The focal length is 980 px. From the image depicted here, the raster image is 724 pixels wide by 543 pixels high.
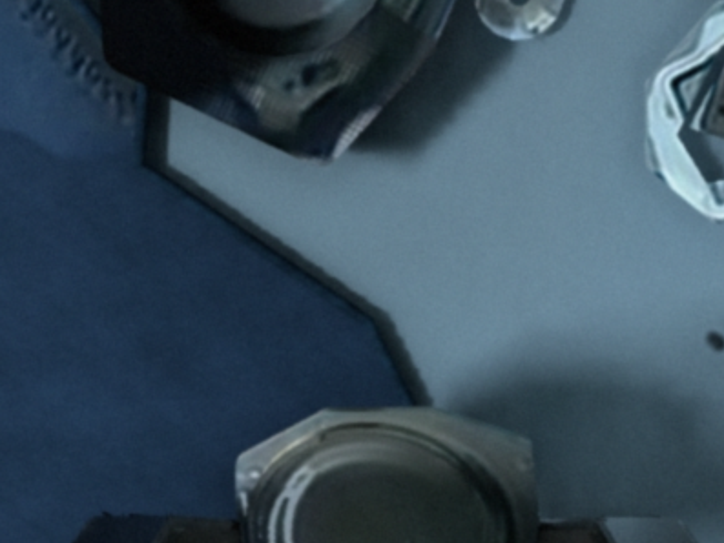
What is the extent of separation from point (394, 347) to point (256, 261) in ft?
0.075

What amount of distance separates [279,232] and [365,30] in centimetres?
3.2

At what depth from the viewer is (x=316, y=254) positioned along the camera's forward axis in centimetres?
13.3

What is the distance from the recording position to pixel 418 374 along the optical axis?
0.138 m

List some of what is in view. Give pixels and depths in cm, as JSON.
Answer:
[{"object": "small washer", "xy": [546, 6], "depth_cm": 12.0}]

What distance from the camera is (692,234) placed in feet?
0.429

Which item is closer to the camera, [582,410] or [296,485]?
[296,485]

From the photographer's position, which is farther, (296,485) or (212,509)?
(212,509)

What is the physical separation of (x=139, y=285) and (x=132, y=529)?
5.1 centimetres

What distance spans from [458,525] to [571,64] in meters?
0.059

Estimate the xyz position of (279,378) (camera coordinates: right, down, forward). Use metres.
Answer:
(-0.011, 0.015, 0.134)

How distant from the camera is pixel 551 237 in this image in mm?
132

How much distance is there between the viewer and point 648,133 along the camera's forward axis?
12.4 centimetres

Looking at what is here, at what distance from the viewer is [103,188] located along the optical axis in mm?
128

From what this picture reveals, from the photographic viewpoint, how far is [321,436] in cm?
10.9

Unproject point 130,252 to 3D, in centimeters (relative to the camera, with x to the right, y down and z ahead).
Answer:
(-3.0, -0.2, 13.0)

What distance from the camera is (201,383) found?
13.5 centimetres
